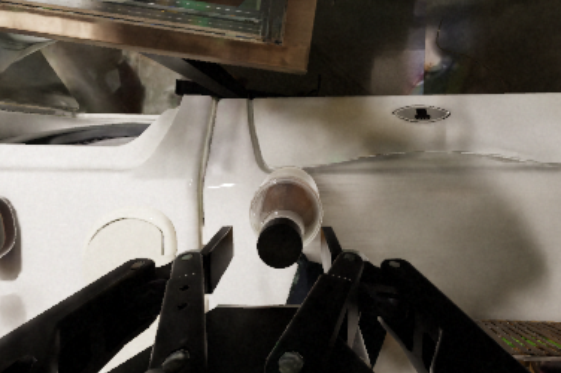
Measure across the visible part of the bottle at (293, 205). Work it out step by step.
Actual size ~ 6.1 cm
Endpoints: (252, 197), (322, 211)
Apparent size = sqrt((322 - 252)**2 + (211 - 197)**2) = 71 px
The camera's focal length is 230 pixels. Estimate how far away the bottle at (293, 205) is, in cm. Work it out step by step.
Depth = focal length * actual size / apparent size = 230 * 6.1 / 71 = 19.8 cm
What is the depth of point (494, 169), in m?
0.339
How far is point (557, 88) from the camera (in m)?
1.209
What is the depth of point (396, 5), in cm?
116.6
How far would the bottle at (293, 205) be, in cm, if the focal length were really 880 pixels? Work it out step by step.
Depth = focal length * actual size / apparent size = 880 * 6.1 / 71 = 75.6 cm
